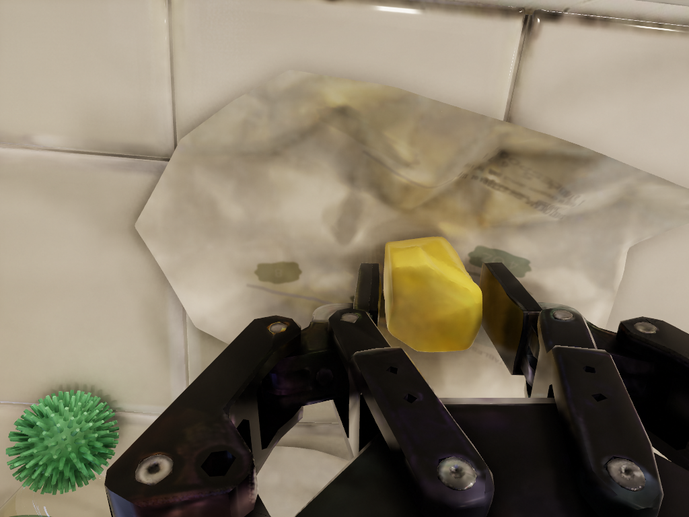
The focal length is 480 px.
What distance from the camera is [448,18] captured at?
0.149 metres

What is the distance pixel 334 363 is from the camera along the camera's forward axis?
0.397 ft

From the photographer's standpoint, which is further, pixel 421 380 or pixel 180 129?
pixel 180 129

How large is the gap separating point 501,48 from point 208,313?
13.3cm

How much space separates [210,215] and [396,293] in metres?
0.070

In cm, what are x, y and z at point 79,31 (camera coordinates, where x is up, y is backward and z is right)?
(7.0, -14.8, -8.2)

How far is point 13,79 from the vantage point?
15.2 cm

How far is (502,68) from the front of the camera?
15.5 centimetres

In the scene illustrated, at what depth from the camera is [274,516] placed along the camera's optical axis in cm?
22.0

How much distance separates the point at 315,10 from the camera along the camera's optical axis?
0.482ft

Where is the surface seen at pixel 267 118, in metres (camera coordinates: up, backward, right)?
(0.041, -0.142, -0.023)

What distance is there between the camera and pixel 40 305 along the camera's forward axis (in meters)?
0.184

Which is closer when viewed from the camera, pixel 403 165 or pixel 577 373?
pixel 577 373

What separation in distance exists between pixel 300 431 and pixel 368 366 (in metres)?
0.129

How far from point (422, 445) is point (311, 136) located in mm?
109

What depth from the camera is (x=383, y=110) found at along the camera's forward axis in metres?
0.138

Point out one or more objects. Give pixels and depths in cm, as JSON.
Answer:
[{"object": "yellow chunk", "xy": [432, 313], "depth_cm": 15.2}, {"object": "green spiky ball", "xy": [49, 447], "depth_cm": 17.4}]

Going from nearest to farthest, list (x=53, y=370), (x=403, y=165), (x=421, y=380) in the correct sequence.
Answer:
(x=421, y=380) < (x=403, y=165) < (x=53, y=370)
